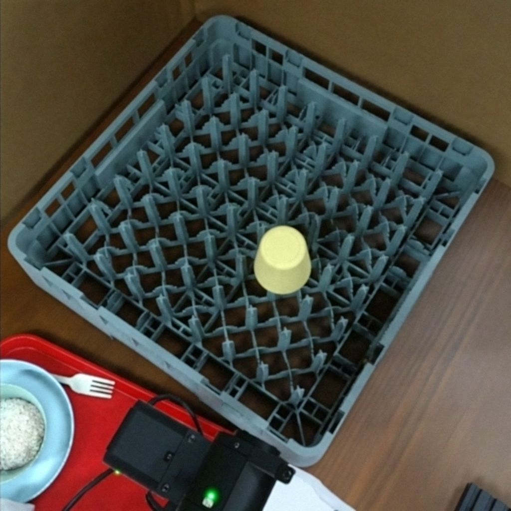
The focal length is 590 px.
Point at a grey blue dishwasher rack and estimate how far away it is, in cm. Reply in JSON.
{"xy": [218, 48], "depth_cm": 96.8}
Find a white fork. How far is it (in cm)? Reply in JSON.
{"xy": [82, 381], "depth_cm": 79.7}
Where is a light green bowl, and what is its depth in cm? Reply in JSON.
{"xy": [7, 389], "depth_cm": 75.2}
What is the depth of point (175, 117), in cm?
97.2
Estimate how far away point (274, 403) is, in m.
0.794
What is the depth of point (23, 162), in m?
0.847
